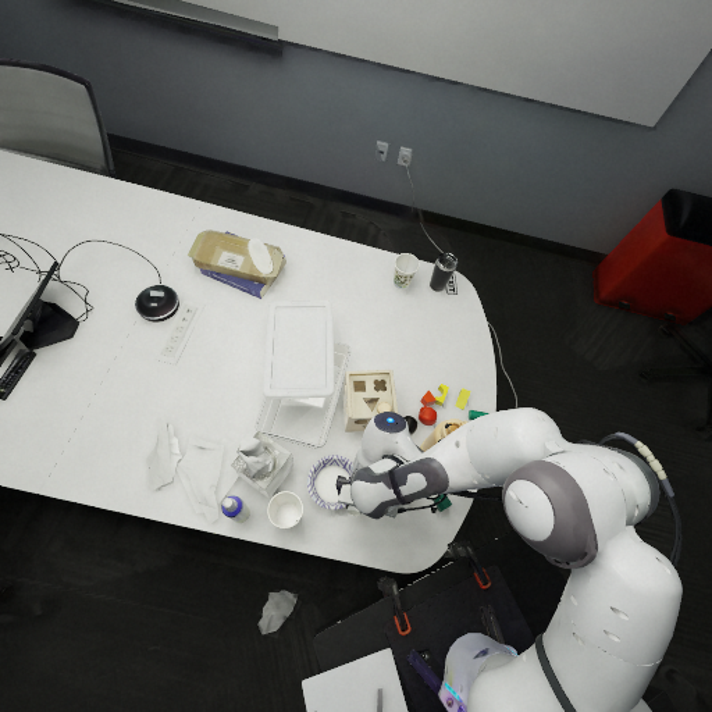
**Question:** The red bin at (665, 242): more than 1 m from the lens or not? Return a boolean.
**Answer:** true

**Question:** closest to cam between the screen at (53, 328) and the surface at (9, 638)?
**Answer:** screen at (53, 328)

**Question:** How far from the camera would you say the wooden shape sorter cube at (356, 385) is in m?
**Answer:** 1.29

